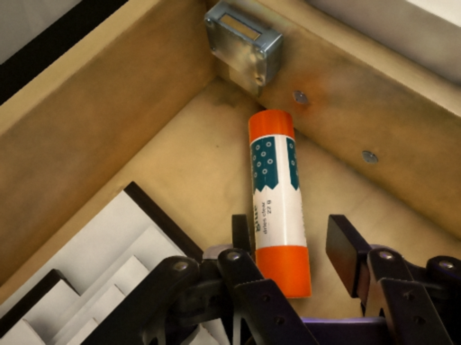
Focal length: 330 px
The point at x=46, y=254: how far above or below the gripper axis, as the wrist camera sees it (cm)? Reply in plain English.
Looks like 2.9 centimeters down.
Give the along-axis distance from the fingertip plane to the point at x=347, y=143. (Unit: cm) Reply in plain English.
3.3 centimeters forward.
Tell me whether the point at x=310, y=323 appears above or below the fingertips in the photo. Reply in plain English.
In the photo, the point at x=310, y=323 is below the fingertips.
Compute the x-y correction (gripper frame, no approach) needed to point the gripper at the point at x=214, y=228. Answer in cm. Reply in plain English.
The alignment correction needed for the point at x=214, y=228 in the gripper's own frame is 3.7 centimeters to the left and 1.3 centimeters down.
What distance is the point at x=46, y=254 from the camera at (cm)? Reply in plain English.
Estimated at 19.9 centimeters.
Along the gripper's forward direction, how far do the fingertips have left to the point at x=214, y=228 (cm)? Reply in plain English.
2.8 centimeters forward.
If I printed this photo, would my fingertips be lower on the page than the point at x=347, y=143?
Yes.
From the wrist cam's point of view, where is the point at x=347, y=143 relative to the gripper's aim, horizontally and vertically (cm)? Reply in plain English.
Translate 3.9 centimeters to the right and 3.7 centimeters up.
